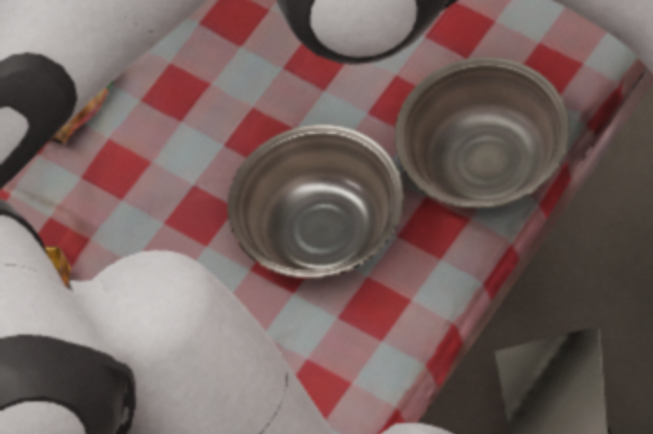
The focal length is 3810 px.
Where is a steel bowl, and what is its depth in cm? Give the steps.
Position in the image: (476, 145)
Edge pixels: (394, 132), (569, 132)
Apparent span = 569 - 394 = 175 px
Actual span ≈ 13.4 cm
Depth = focal length · actual span / apparent span = 3810 · 13.4 / 175 = 291.7 cm
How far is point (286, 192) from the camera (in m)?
2.928
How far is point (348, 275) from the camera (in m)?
2.893
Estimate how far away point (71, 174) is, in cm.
295.5
